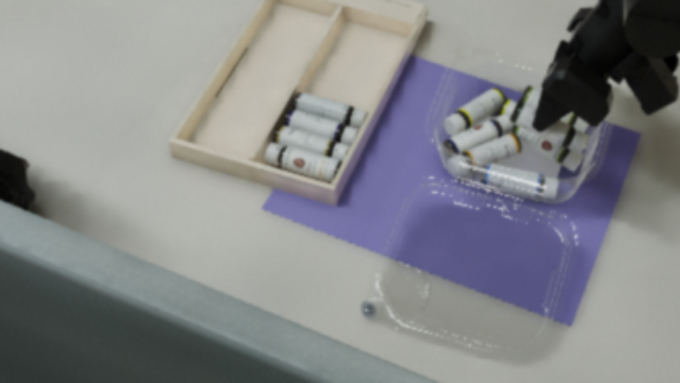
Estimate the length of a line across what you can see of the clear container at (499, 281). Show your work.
True size ≈ 16.2 cm
Opposite edges: (415, 179), (575, 227)
Size in the image = √((575 - 415)² + (227 - 179)²) = 167 px
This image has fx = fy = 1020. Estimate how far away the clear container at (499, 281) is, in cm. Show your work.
Distance = focal length × true size / size in the image = 1020 × 16.2 / 167 = 98.9 cm
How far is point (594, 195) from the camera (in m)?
1.060
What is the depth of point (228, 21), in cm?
118.5
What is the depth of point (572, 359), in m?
0.933
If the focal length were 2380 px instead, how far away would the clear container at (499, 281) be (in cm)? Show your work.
Distance = focal length × true size / size in the image = 2380 × 16.2 / 167 = 230.9 cm
